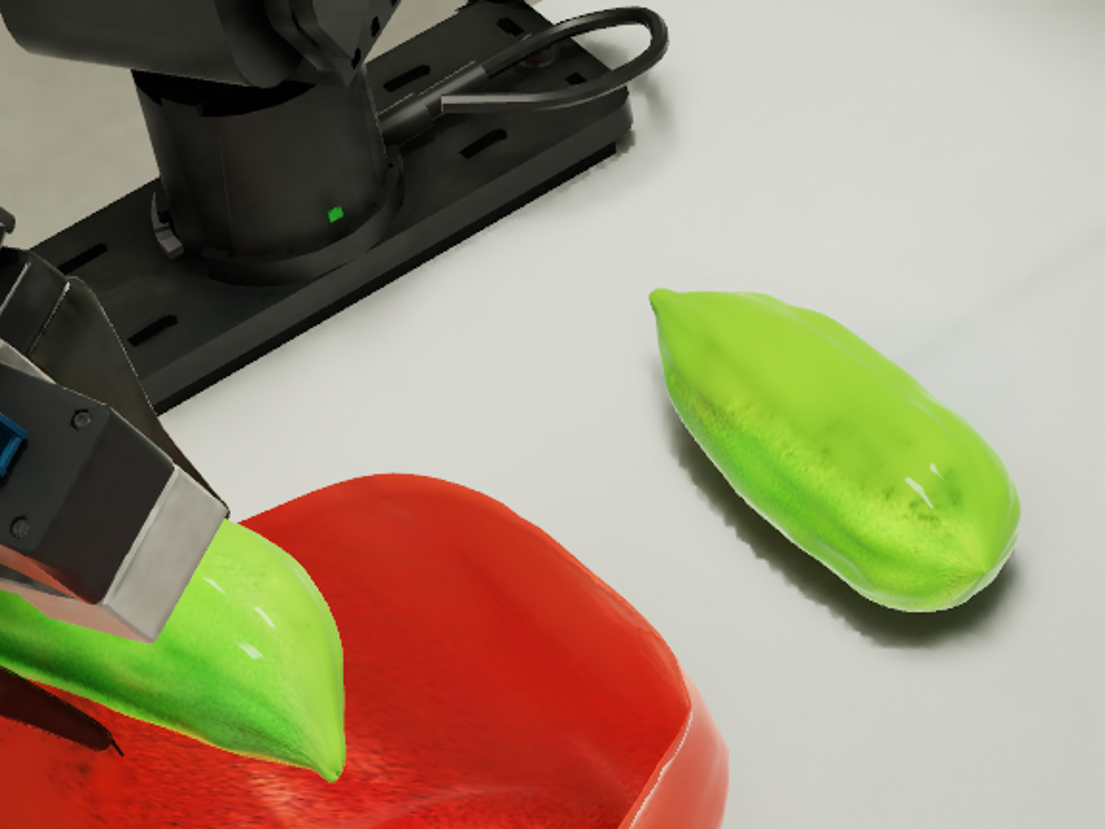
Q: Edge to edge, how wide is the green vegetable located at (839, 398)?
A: 5.0 cm
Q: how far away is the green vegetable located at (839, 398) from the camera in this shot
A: 85.1 cm
